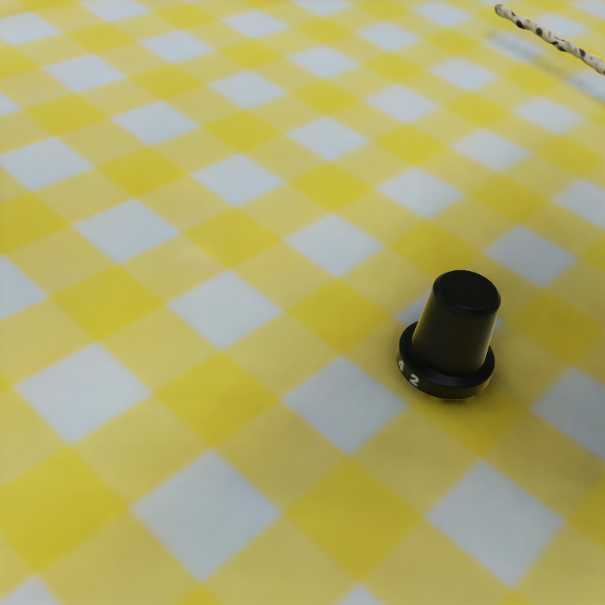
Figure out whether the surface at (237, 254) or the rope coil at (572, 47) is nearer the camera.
surface at (237, 254)
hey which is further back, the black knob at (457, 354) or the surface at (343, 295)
surface at (343, 295)
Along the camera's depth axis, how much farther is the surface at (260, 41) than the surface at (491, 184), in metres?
0.077
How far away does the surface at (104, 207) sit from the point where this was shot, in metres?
0.284
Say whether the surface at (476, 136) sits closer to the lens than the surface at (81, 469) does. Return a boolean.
false
